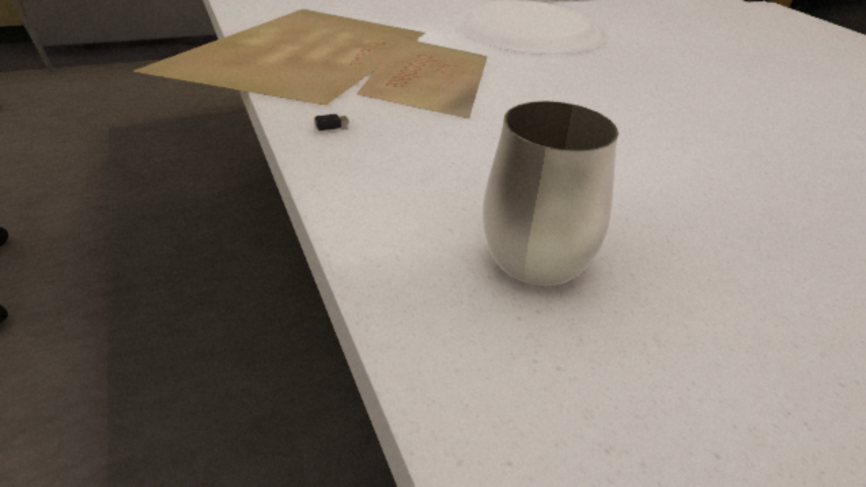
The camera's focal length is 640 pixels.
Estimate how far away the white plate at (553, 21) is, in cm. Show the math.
Actual size ≈ 22.4 cm
Opposite edges: (454, 19), (606, 34)
Size in the image = sqrt((606 - 454)^2 + (34 - 19)^2) = 153 px
Depth = focal length * actual size / size in the image = 640 * 22.4 / 153 = 93.7 cm
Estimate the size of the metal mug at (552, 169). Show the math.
Actual size ≈ 12.6 cm
Opposite edges: (534, 284), (564, 102)
Size in the image = sqrt((564 - 534)^2 + (284 - 102)^2) = 184 px
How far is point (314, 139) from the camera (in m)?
0.61
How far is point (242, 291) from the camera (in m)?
1.77
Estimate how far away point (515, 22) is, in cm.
91.0
